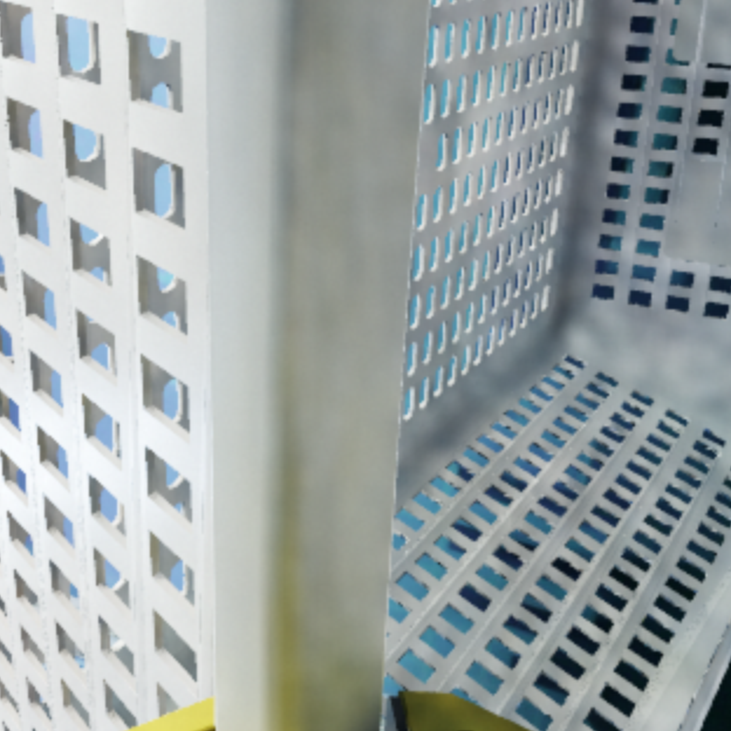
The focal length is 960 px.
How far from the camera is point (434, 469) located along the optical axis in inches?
12.27

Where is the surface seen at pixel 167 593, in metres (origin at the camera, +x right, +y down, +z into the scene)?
(-0.022, 0.024, 0.105)

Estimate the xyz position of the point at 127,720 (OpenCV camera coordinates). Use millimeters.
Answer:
(-53, 77, 216)

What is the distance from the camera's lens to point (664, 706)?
261mm

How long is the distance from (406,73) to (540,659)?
9.09 inches

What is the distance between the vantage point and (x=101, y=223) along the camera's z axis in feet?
0.30

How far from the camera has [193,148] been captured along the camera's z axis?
77mm

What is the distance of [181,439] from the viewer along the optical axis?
3.64 inches

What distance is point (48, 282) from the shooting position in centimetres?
10.7

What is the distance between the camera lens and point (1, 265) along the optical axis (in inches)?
23.05

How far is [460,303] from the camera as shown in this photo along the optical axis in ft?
1.04

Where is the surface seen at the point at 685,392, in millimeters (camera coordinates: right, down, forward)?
(121, 8, 385)

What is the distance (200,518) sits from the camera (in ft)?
0.31
